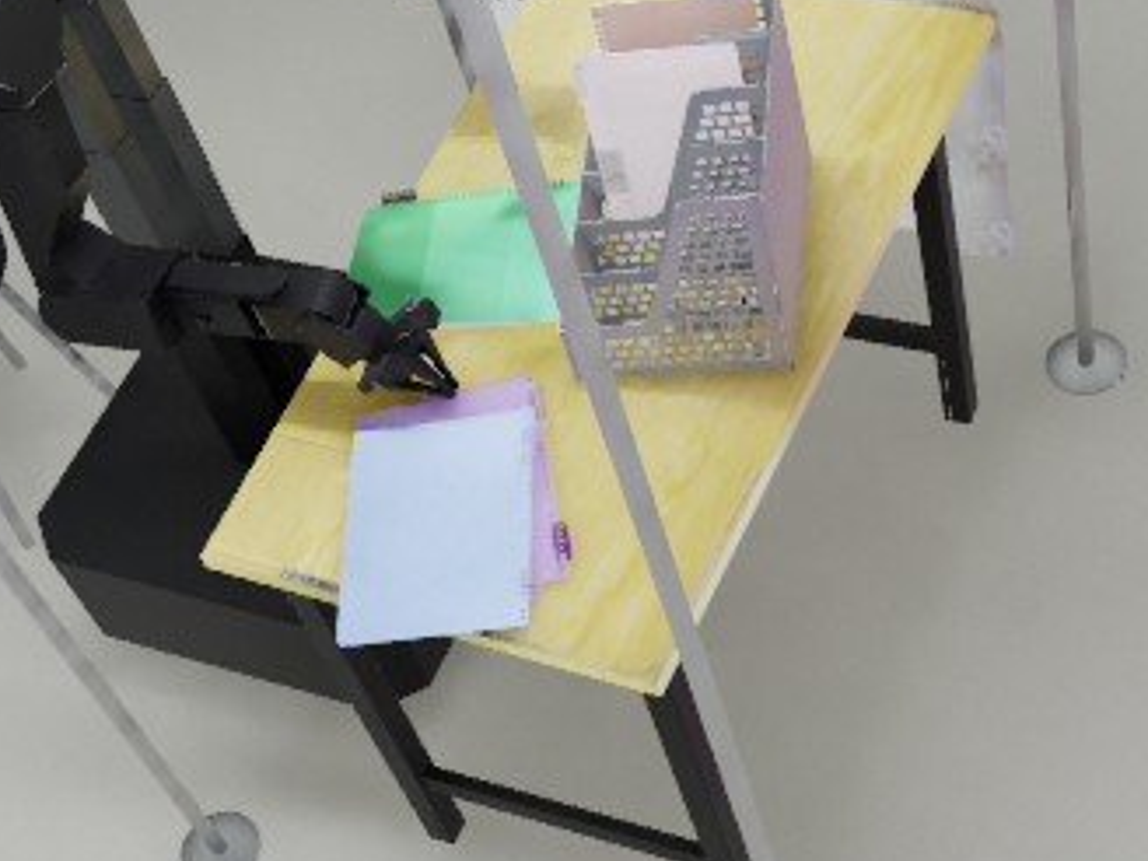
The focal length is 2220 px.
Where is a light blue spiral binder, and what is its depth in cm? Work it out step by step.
Position in the image: (425, 516)
Endpoints: (346, 524), (531, 529)
Span in the image = sqrt((531 - 346)^2 + (529 - 524)^2) = 185 px
Real span ≈ 21.4 cm
Distance = focal length * real span / span in the image = 2220 * 21.4 / 185 = 256.8 cm
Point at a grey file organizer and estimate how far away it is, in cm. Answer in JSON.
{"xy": [785, 190], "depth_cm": 242.5}
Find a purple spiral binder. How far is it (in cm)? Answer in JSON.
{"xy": [418, 411], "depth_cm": 255.5}
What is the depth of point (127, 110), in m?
2.778
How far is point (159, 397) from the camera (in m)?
3.351
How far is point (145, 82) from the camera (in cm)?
273.3
